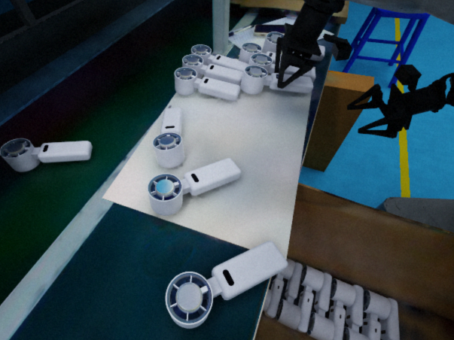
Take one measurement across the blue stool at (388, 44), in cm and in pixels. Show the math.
Physical size ~ 41.4 cm
Opposite edges: (360, 30), (410, 55)
Size in pixels = sqrt((410 - 360)**2 + (55 - 30)**2) = 56 px
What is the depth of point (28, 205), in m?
0.430
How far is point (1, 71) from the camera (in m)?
0.781
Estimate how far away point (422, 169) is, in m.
1.201
